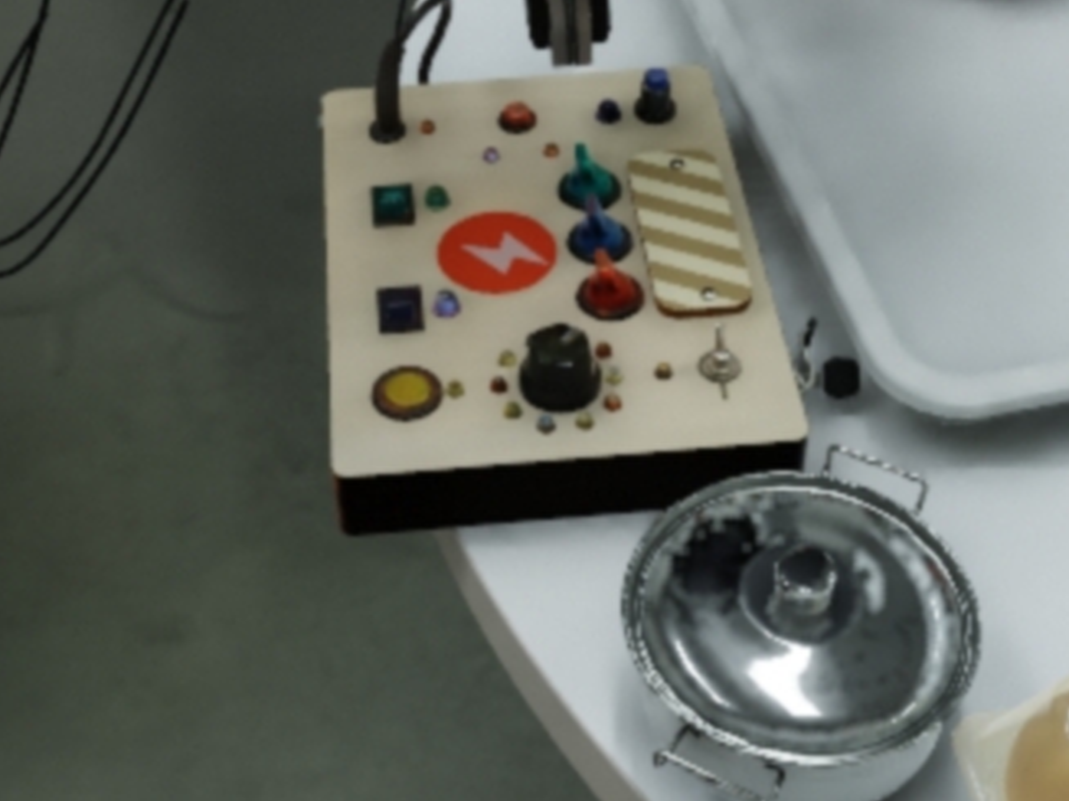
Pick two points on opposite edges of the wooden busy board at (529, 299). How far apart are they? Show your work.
Real span ≈ 14.9 cm
Edges: (327, 314), (767, 282)
Apparent span = sqrt((767 - 327)^2 + (314 - 282)^2) = 441 px
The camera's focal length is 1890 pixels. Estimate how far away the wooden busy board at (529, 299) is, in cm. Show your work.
Distance = focal length * real span / apparent span = 1890 * 14.9 / 441 = 63.9 cm
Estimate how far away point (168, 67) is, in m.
2.008
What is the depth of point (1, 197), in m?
1.853
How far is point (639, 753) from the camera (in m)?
0.538
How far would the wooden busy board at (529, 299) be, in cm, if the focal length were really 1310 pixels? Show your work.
Distance = focal length * real span / apparent span = 1310 * 14.9 / 441 = 44.3 cm
